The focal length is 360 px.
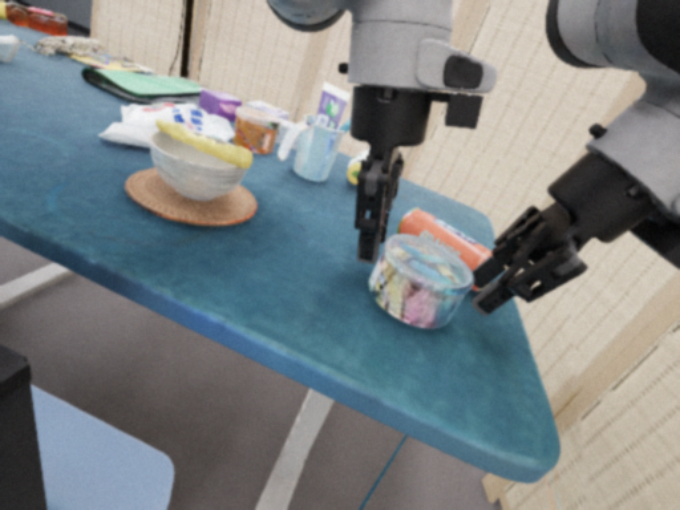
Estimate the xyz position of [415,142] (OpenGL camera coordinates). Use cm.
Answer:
(6.9, 10.4, -33.2)

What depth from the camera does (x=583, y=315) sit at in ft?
3.075

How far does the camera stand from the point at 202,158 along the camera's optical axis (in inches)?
19.35

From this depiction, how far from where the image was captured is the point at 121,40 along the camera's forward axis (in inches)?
57.91

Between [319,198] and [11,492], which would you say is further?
[319,198]

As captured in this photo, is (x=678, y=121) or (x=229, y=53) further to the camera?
(x=229, y=53)

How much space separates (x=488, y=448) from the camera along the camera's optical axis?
0.929ft

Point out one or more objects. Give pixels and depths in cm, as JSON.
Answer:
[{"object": "honey bottle", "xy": [39, 23], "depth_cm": 91.9}, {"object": "lumpy yellow stick", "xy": [215, 149], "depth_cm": 42.0}, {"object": "woven brown round placemat", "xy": [145, 187], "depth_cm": 43.0}, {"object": "light blue cup", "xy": [308, 158], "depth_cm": 63.8}, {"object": "round tub", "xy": [397, 291], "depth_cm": 37.3}]

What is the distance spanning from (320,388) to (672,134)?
33.3 centimetres

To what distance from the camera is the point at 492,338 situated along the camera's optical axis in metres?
0.417

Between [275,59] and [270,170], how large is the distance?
97.9 centimetres

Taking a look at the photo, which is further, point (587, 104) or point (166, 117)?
point (587, 104)

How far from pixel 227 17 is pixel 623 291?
5.228ft

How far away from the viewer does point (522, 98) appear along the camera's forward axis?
1107 millimetres

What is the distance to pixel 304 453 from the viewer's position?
0.844 meters

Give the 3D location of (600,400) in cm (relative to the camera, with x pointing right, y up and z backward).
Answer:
(60.3, -33.6, -82.9)

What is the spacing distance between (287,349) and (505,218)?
112.1 centimetres

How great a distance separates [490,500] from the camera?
1064 mm
